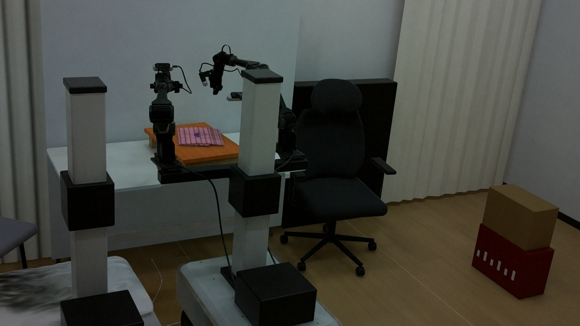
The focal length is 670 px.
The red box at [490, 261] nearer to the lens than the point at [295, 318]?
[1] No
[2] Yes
[1] No
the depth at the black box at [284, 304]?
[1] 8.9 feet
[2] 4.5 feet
[1] 8.9 feet
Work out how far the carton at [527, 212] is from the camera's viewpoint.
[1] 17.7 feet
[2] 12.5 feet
[2] 12.5 feet
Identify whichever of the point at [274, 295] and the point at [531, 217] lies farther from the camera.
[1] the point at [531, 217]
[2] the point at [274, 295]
[1] the point at [531, 217]
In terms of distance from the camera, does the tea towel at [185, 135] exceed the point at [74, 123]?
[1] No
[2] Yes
[2] Yes
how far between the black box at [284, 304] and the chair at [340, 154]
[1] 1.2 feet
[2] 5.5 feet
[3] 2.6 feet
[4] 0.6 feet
[2] 5.5 feet
